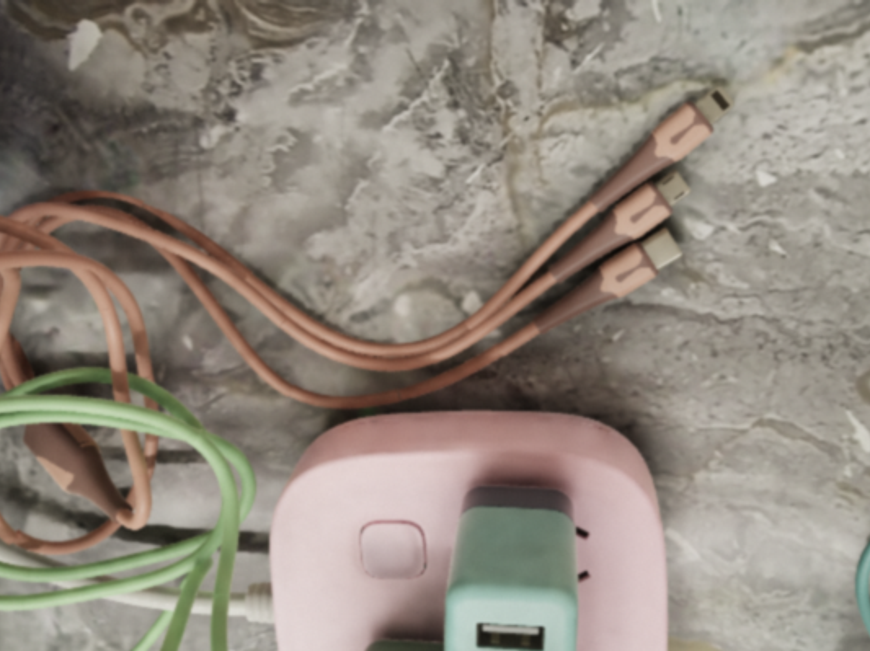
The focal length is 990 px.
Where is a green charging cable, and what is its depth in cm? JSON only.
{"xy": [180, 426], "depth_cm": 22.1}
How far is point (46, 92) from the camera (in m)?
0.245
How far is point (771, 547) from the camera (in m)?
0.265
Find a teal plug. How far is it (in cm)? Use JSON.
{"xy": [505, 597], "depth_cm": 18.8}
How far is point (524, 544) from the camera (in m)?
0.203
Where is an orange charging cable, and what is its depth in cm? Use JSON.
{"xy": [26, 229], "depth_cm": 20.4}
